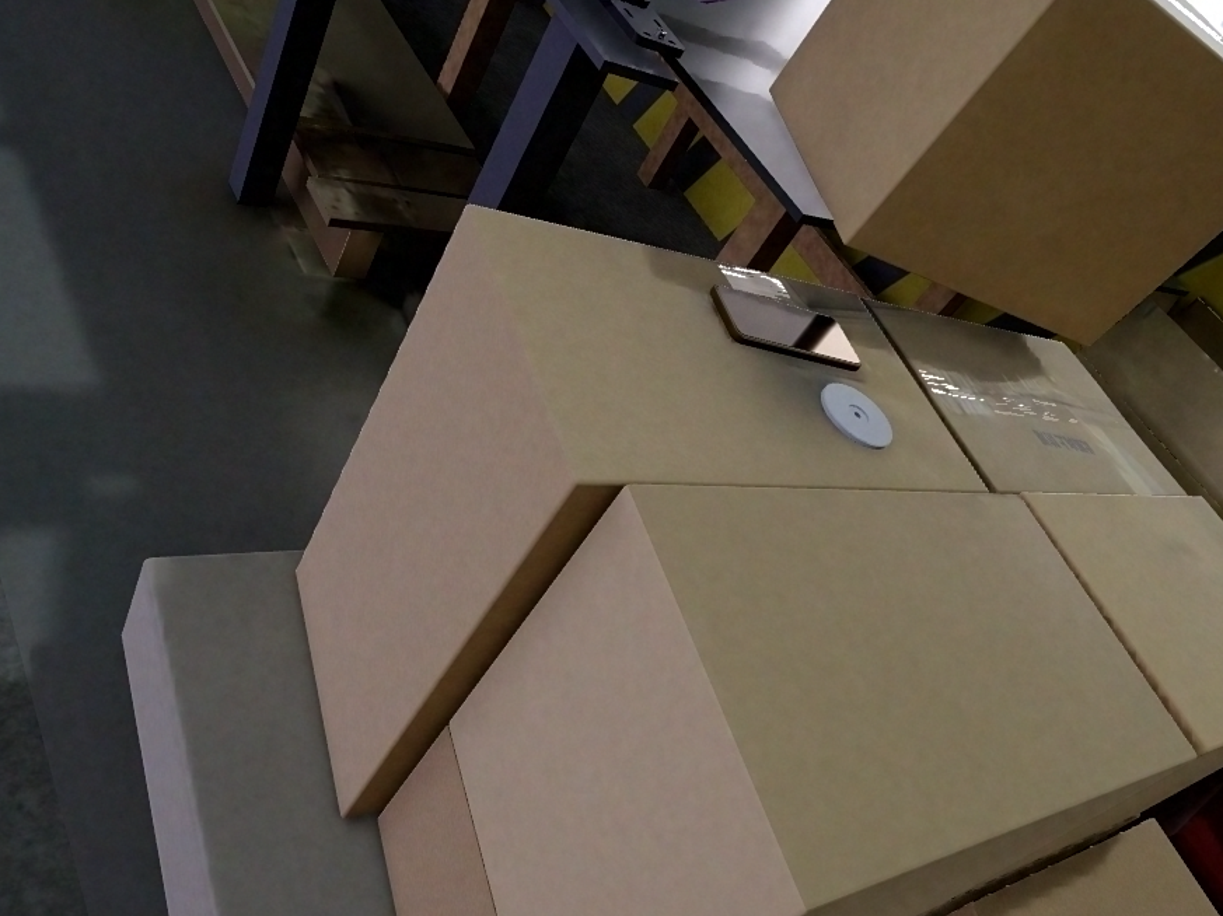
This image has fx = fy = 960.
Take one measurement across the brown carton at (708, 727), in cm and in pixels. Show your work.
Real size ≈ 57.1 cm
Edges: (476, 832), (1068, 567)
Size in the image = √((1068 − 476)² + (832 − 567)²) = 649 px
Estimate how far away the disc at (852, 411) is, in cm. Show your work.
Real size ≈ 7.9 cm
Edges: (826, 385), (886, 445)
Size in the image = √((886 − 826)² + (445 − 385)²) = 85 px
Distance from the camera = focal length × real size ÷ size in the image = 960 × 7.9 ÷ 85 = 89.2 cm
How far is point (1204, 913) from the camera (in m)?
1.241
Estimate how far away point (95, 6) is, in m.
1.818
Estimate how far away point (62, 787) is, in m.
0.960
